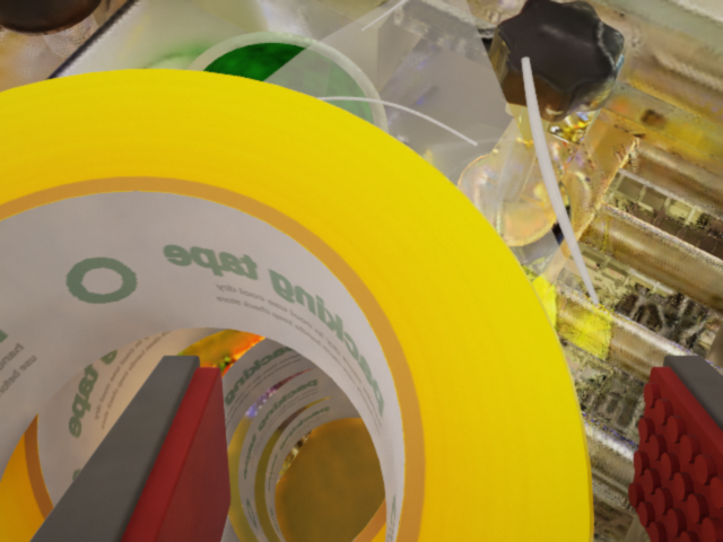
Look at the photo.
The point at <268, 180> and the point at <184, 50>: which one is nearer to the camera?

Pretty sure it's the point at <268, 180>.

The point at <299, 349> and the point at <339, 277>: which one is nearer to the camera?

Pretty sure it's the point at <339, 277>.

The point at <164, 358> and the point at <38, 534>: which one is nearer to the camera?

Pretty sure it's the point at <38, 534>.

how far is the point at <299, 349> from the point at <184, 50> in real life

Roughly 10.2 in in a straight line.

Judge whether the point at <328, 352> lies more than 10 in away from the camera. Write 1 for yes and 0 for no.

0

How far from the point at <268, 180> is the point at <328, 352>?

roughly 1.7 in

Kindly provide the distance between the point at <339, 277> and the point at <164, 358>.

roughly 1.0 in

